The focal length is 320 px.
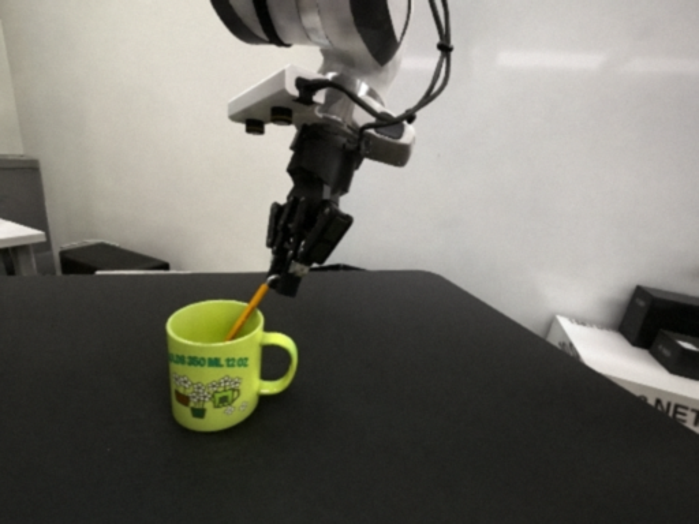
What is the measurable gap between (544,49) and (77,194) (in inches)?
83.20

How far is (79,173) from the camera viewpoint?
1632 mm

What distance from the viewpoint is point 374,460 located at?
0.969ft

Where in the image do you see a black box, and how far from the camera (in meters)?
[668,314], 0.805 meters

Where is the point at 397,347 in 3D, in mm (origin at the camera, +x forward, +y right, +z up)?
(480, 72, -127)

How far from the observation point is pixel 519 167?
0.941 metres

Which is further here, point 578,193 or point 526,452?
point 578,193

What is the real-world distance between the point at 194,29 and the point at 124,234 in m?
1.004

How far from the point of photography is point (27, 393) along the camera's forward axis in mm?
316

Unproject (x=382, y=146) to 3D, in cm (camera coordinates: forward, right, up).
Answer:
(34.2, 3.5, 12.2)

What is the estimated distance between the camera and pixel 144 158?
4.772ft

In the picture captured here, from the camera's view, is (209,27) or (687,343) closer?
(687,343)

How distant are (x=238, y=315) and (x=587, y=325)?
101.7 centimetres

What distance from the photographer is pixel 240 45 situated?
1.159 m

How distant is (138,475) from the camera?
0.256 m

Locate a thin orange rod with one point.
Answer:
(266,284)

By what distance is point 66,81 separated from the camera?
59.43 inches

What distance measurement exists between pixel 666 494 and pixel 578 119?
88.4 cm

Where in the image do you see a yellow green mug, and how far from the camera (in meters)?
(231, 388), 0.293 meters

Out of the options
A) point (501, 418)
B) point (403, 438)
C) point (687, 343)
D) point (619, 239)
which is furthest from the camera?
point (619, 239)
